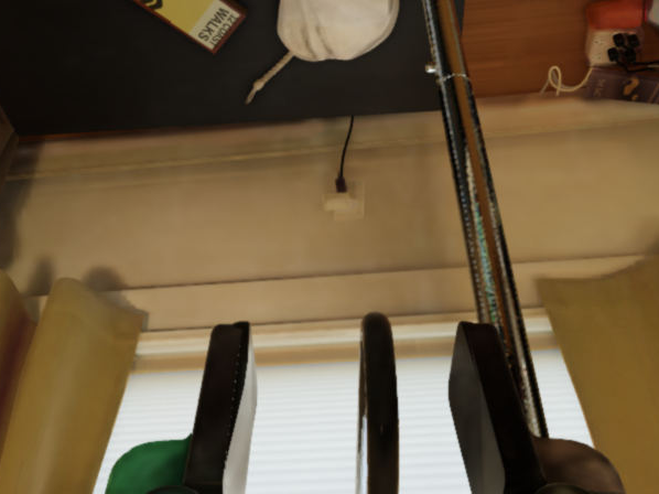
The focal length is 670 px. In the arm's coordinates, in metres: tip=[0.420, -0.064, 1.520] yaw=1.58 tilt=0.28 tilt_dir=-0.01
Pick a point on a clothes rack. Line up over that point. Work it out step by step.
Clothes rack: pixel (486, 276)
Going straight down, the gripper lands: above the image
Gap right in the image ≈ 0.089 m
Gap up in the image ≈ -0.189 m
Image right, in the arm's axes = (cos(yaw), sin(yaw)) = (cos(1.58), sin(1.58)) = (-0.009, 1.000)
Image up, in the arm's axes = (-sin(yaw), cos(yaw)) = (-1.000, -0.009)
Move = gap right × image right + gap up × image up = 0.089 × (-0.009, 1.000) + (-0.189) × (-1.000, -0.009) = (0.188, 0.091) m
Goal = tip + move = (0.420, -0.064) + (0.188, 0.091) = (0.608, 0.027) m
Distance to move = √(0.188² + 0.091²) = 0.209 m
Lined up to begin with (within 0.02 m)? 0.209 ≥ 0.02, so no
